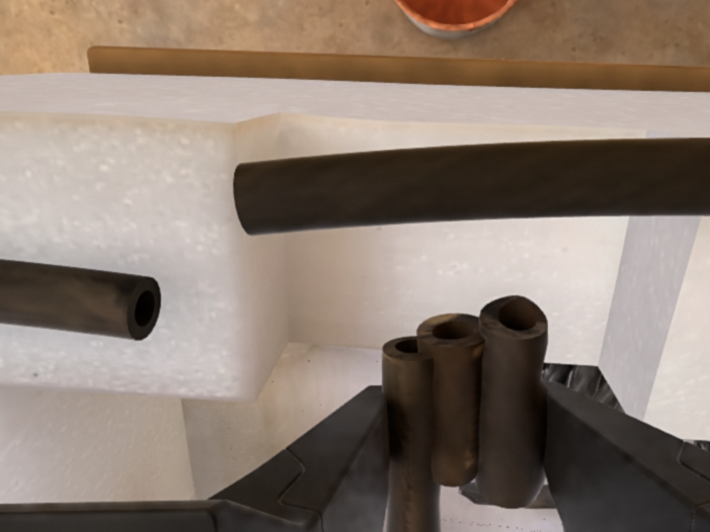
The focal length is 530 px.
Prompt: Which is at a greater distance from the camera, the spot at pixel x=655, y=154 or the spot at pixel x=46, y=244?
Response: the spot at pixel x=46, y=244

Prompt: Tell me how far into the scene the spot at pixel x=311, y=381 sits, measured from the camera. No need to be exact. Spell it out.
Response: twenty-four centimetres

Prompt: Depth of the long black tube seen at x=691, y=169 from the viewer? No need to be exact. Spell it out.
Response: seven centimetres

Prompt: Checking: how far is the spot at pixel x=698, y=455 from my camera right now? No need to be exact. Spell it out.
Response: six centimetres

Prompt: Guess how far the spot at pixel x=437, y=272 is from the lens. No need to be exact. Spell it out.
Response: twelve centimetres

